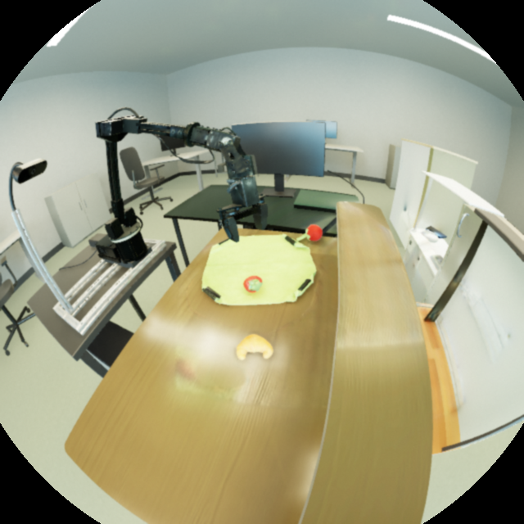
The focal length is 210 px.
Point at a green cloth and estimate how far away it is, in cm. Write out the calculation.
Location: (281, 262)
Edge pixels: (203, 271), (315, 268)
Apparent size = sqrt((315 - 203)**2 + (271 - 268)**2) = 112 px
Actual size ~ 29.5 cm
Distance from the camera = focal length * actual size / apparent size = 210 * 29.5 / 112 = 55.3 cm
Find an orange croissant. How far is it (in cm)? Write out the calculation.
Location: (246, 343)
Edge pixels: (236, 347), (271, 345)
Apparent size = sqrt((271 - 236)**2 + (347 - 345)**2) = 35 px
Actual size ~ 6.1 cm
Distance from the camera = focal length * actual size / apparent size = 210 * 6.1 / 35 = 36.6 cm
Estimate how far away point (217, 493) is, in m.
0.157
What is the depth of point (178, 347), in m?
0.365
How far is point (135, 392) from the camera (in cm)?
28.0
